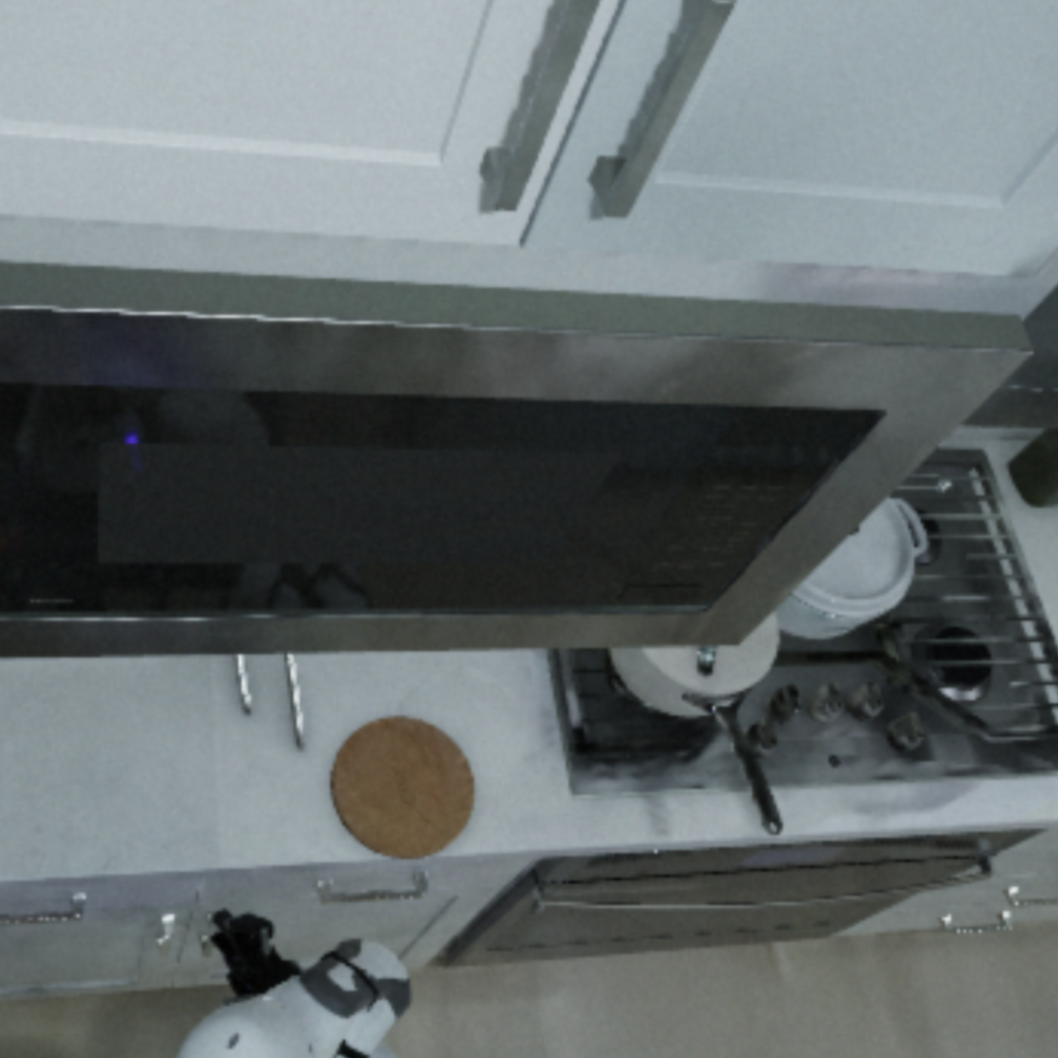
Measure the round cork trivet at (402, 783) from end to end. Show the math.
Actual size ≈ 18.3 cm
Endpoints: (402, 716), (402, 858)
Size in pixels = 858 − 716 = 142 px
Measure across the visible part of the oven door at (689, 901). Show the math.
Actual size ≈ 78.5 cm
Endpoints: (480, 918), (986, 878)
Size in pixels = √((986 − 480)² + (918 − 878)²) = 508 px
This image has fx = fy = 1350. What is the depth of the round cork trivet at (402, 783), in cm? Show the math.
Depth = focal length × actual size ÷ size in pixels = 1350 × 18.3 ÷ 142 = 174.0 cm
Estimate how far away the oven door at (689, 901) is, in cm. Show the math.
Depth = focal length × actual size ÷ size in pixels = 1350 × 78.5 ÷ 508 = 208.6 cm
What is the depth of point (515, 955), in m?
2.367
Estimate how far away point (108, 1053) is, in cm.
234.8
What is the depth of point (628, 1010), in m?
2.588
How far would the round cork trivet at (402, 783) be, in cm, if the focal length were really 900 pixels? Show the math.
Depth = focal length × actual size ÷ size in pixels = 900 × 18.3 ÷ 142 = 116.0 cm
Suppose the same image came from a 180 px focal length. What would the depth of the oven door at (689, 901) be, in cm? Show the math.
Depth = focal length × actual size ÷ size in pixels = 180 × 78.5 ÷ 508 = 27.8 cm
